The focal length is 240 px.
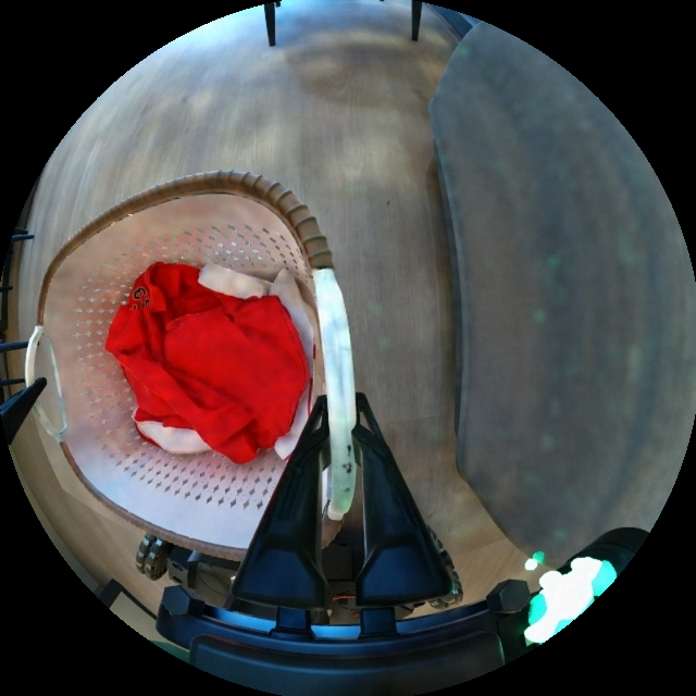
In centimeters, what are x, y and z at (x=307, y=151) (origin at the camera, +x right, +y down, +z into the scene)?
(-6.8, -32.9, 31.3)

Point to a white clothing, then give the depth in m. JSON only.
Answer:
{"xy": [245, 283], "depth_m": 0.188}

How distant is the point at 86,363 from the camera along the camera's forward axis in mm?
153

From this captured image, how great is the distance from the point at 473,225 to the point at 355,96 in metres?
0.403

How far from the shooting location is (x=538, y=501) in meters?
0.115

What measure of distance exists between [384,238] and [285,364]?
252mm

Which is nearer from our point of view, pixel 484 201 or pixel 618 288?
pixel 618 288

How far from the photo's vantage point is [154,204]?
87 mm

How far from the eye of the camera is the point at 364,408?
0.087 m

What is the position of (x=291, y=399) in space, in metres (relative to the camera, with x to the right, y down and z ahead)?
(-0.043, 0.039, 0.179)

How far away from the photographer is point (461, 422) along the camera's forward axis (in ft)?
0.825

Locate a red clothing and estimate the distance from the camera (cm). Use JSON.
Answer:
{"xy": [219, 370], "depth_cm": 19.1}

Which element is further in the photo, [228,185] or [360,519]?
[360,519]

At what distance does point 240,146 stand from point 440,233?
389 mm

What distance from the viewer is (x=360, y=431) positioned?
0.074m

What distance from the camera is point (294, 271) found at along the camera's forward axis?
0.212 meters

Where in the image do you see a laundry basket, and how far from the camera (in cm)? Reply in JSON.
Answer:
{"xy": [133, 222], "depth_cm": 9.5}

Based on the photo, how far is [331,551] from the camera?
32.1cm

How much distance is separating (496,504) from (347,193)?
0.441m

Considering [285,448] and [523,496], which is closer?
[523,496]
